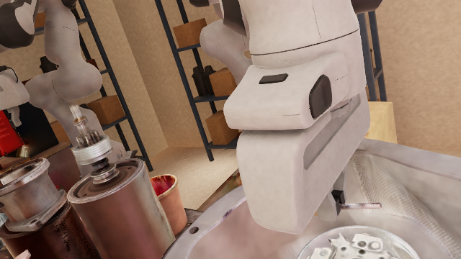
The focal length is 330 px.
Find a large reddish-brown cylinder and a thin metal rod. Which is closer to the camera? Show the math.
Large reddish-brown cylinder: pixel (137, 228), depth ≈ 53.2 cm
Thin metal rod: pixel (379, 206), depth ≈ 28.9 cm
Depths: 28.9 < 53.2
Answer: thin metal rod
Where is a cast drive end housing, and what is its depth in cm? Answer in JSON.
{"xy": [34, 203], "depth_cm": 57.6}
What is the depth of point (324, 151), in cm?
26.1
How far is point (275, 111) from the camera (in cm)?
20.8
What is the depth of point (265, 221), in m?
0.235
